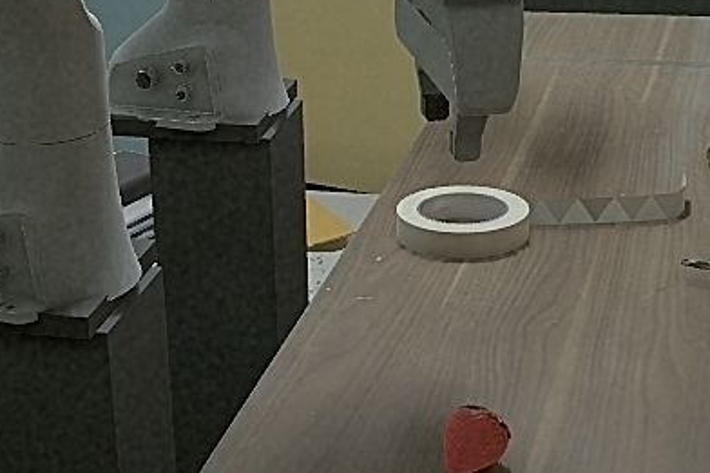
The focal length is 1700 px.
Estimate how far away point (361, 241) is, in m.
1.531
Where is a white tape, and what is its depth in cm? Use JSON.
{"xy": [511, 216], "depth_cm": 149.7}
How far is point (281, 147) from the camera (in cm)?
186.9
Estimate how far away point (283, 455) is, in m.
1.180
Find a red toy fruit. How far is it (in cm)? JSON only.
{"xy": [486, 434], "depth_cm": 112.4}
